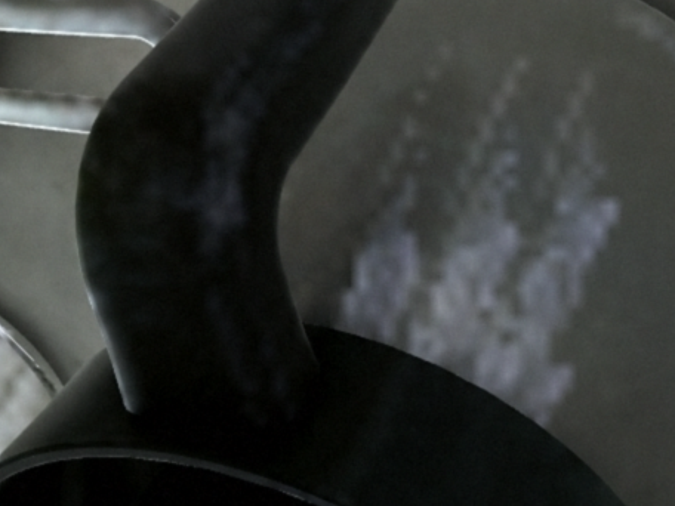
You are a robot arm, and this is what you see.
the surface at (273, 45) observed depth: 14.5 centimeters.
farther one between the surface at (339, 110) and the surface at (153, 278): The surface at (339, 110).
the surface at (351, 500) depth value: 13.5 centimeters.
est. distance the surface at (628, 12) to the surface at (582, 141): 5.1 centimeters.
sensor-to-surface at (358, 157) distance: 19.9 centimeters.
